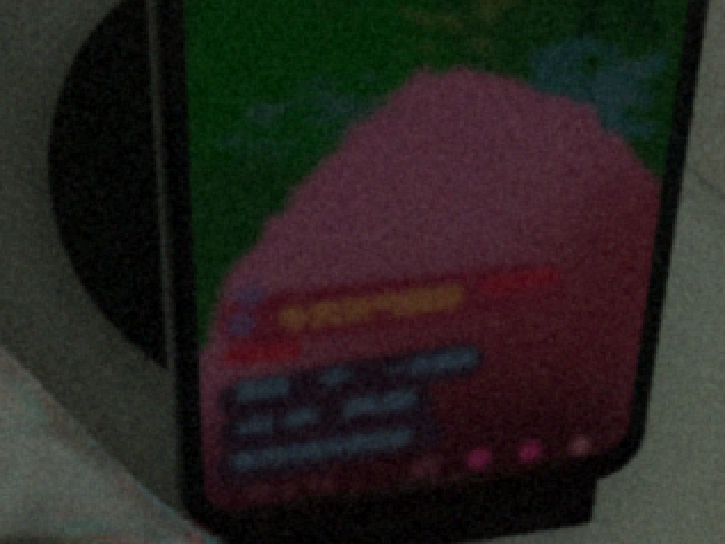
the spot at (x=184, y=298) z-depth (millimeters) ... 248
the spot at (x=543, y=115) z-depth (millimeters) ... 248
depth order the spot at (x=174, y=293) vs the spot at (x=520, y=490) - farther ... spot at (x=520, y=490)
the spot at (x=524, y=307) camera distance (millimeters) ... 266
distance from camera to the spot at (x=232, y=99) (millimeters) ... 233
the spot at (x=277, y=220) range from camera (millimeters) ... 246
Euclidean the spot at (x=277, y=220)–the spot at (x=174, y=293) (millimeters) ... 19
